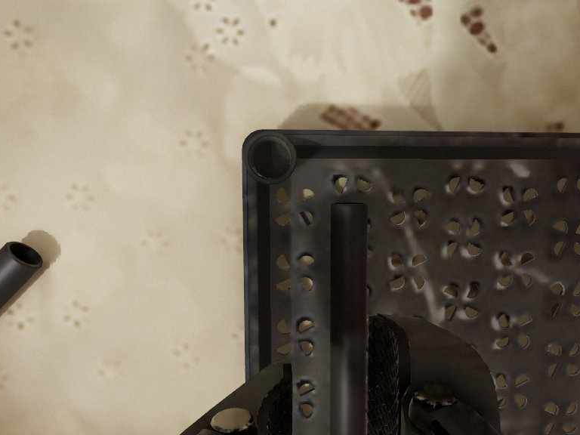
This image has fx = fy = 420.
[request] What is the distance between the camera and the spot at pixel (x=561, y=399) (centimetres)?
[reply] Approx. 17.0 cm.
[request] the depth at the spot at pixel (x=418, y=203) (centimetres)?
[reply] Approx. 16.2 cm.
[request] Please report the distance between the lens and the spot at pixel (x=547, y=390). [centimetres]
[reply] Approx. 16.9 cm.
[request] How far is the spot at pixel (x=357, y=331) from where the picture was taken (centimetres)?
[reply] Approx. 15.3 cm.
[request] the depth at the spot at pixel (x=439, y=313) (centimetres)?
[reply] Approx. 16.6 cm.
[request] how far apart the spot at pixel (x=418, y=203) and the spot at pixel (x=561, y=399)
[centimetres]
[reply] Approx. 10.3 cm.
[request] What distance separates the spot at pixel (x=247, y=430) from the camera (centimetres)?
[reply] Approx. 7.9 cm.
